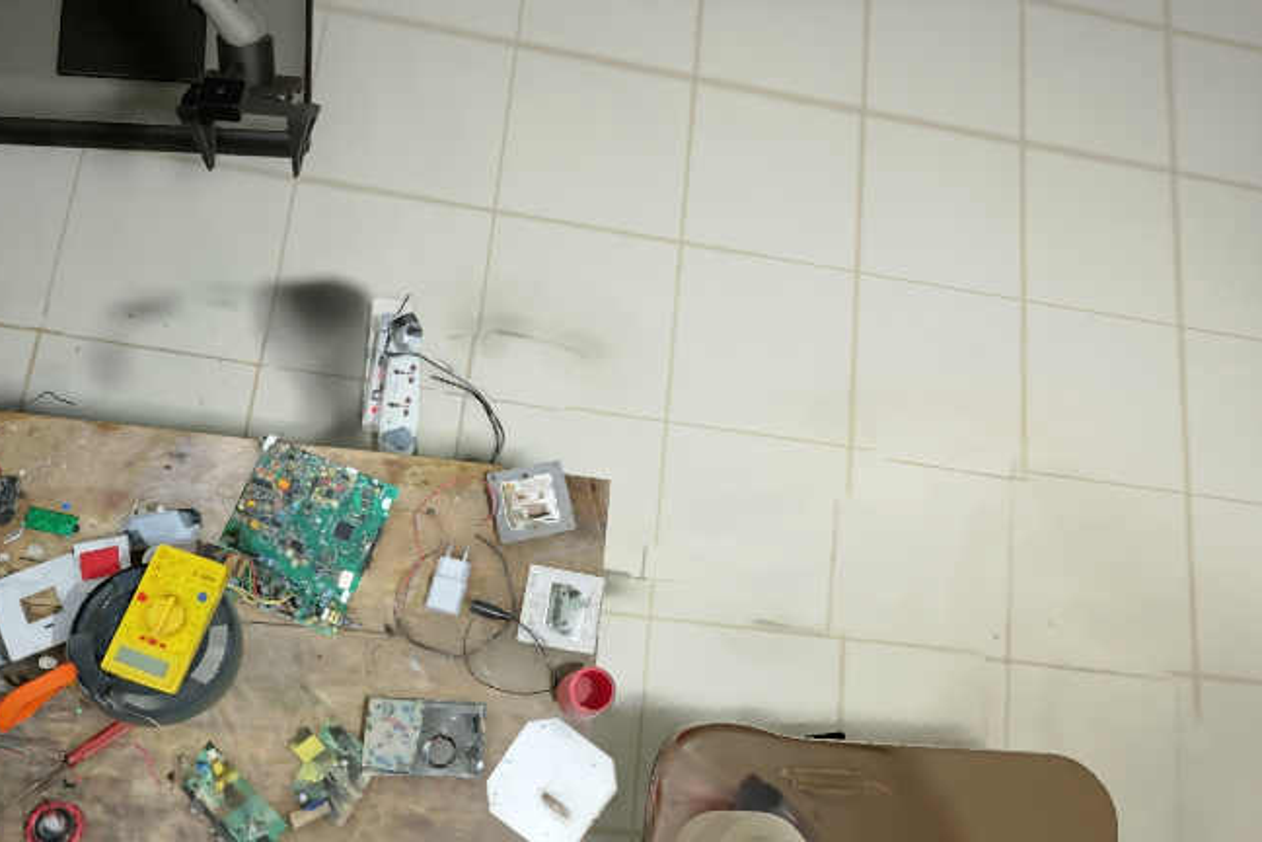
- Is the width of the yellow multimeter above 0.03m?
- yes
- how far away is the white power strip at 398,441 from the camera in this shot
Round it. Reply in plain English.
- From the viewpoint of this photo, the white power strip at 398,441 is 1.9m away.
